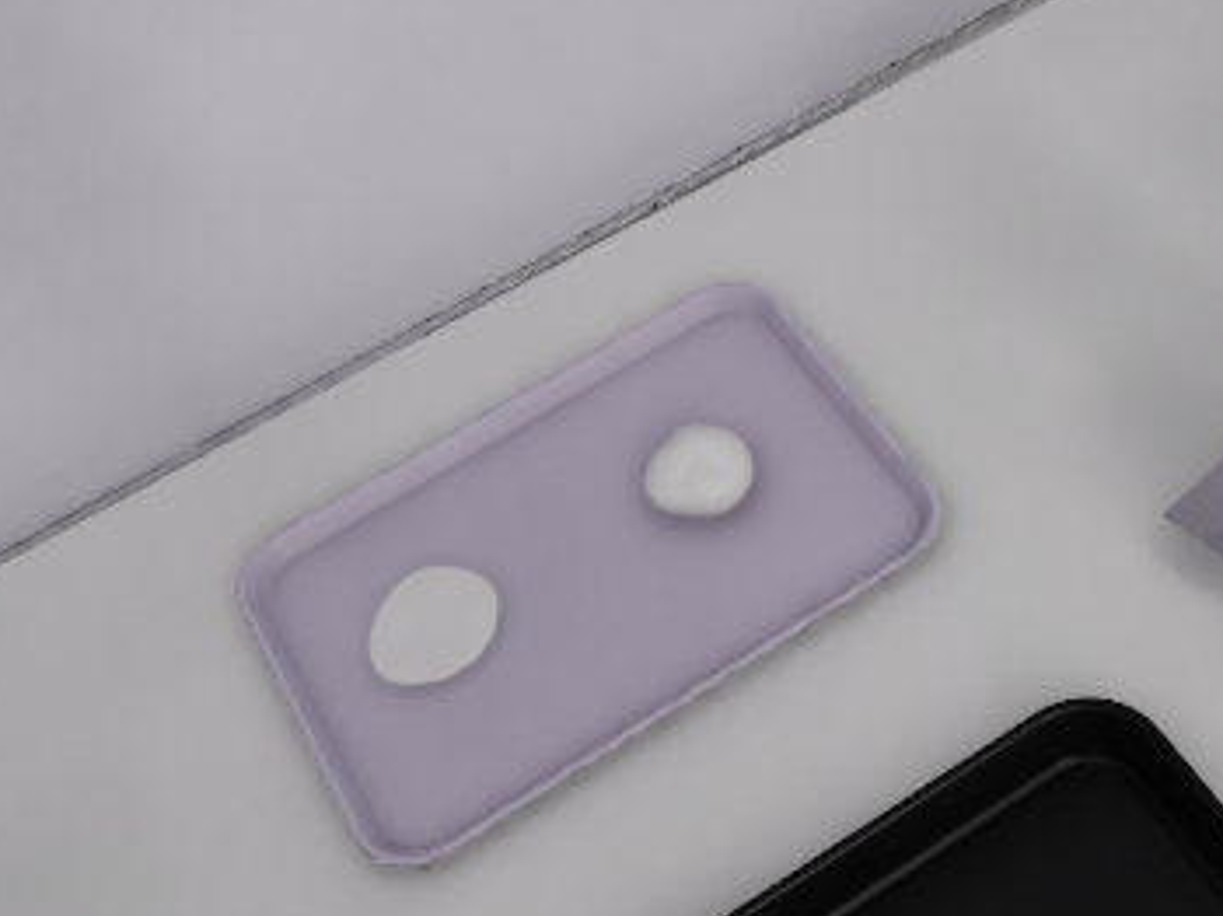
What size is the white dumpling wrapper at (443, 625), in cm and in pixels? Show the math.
True size ~ 6.2 cm
Edges: (374, 625), (495, 625)
Apparent size = 495 - 374 = 121 px
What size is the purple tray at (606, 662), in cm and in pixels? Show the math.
True size ~ 31.3 cm
Edges: (300, 732), (848, 385)
Apparent size = sqrt((848 - 300)**2 + (732 - 385)**2) = 649 px
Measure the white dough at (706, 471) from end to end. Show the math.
True size ~ 5.2 cm
Edges: (647, 471), (751, 471)
Apparent size = 751 - 647 = 104 px
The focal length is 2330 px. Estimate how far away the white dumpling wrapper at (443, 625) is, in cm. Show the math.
Distance = focal length * true size / apparent size = 2330 * 6.2 / 121 = 119.4 cm
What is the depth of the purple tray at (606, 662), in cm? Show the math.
Distance = focal length * true size / apparent size = 2330 * 31.3 / 649 = 112.4 cm
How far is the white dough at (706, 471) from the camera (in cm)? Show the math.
Distance = focal length * true size / apparent size = 2330 * 5.2 / 104 = 116.5 cm
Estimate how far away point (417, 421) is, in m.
1.241
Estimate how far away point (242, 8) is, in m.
1.151
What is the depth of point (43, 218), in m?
1.154
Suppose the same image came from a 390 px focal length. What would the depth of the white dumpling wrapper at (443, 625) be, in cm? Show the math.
Distance = focal length * true size / apparent size = 390 * 6.2 / 121 = 20.0 cm
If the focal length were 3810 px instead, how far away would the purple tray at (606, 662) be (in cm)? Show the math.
Distance = focal length * true size / apparent size = 3810 * 31.3 / 649 = 183.7 cm
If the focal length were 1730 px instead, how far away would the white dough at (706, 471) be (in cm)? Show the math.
Distance = focal length * true size / apparent size = 1730 * 5.2 / 104 = 86.5 cm
